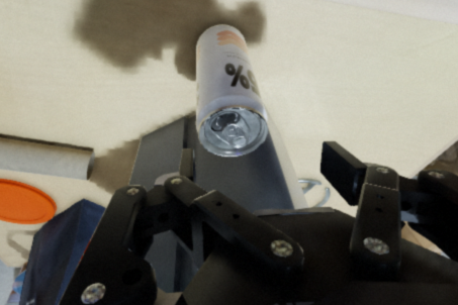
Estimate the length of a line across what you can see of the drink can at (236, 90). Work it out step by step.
True span ~ 5.3 cm
Opposite edges: (196, 90), (259, 90)
Span in the image = 259 - 196 = 63 px
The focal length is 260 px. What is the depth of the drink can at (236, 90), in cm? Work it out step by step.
Distance from the camera = focal length * true span / span in the image = 260 * 5.3 / 63 = 21.9 cm
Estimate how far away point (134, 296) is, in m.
0.07
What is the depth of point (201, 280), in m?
0.07
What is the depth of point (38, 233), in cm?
60.7
